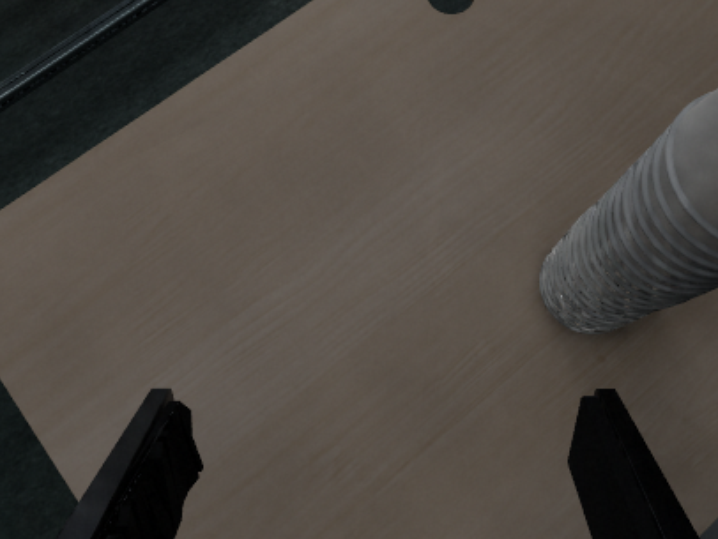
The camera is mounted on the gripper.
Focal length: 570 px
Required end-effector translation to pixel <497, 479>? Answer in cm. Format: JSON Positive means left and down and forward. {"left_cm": -8.2, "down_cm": 28.7, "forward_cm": 22.6}
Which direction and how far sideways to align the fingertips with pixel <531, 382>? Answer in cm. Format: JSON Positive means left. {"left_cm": -11.4}
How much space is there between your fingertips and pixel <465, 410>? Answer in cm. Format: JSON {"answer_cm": 36.8}
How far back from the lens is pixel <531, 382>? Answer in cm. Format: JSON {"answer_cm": 47.5}
